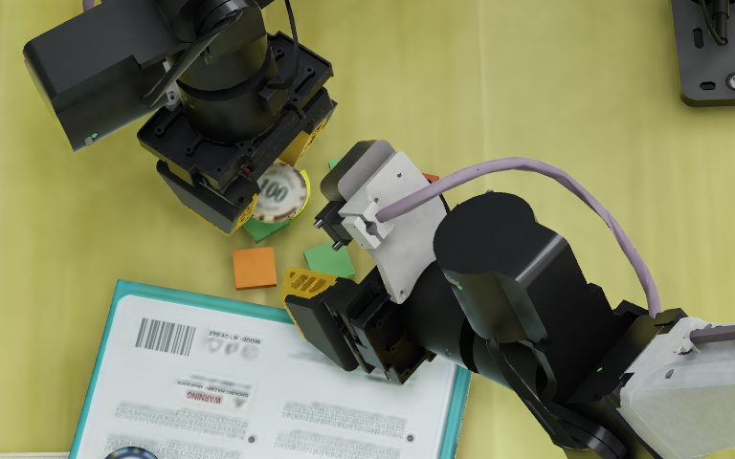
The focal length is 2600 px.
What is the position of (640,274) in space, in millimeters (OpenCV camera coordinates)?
(148, 25, 1408)

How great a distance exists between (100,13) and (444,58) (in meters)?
0.373

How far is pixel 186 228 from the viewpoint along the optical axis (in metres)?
1.635

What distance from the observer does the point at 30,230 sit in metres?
1.632

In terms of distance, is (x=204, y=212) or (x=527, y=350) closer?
(x=527, y=350)

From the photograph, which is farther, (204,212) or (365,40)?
(365,40)

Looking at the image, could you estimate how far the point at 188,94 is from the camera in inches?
56.30

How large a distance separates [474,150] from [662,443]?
1.247ft

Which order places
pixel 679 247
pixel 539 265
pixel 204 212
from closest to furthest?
pixel 539 265 < pixel 204 212 < pixel 679 247

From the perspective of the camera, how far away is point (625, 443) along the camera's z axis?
135.3 centimetres

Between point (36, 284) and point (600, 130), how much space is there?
371 mm

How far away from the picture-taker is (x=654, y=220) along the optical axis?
1.642 metres

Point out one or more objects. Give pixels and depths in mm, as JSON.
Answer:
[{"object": "orange square tile", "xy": [262, 272], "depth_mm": 1617}]

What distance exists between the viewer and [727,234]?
64.52 inches

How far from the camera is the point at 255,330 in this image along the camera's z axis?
156.7 centimetres

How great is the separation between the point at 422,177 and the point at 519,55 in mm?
268

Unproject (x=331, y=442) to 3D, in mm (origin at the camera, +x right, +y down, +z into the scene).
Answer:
(-21, 126, 1539)

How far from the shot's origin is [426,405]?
1.550 metres
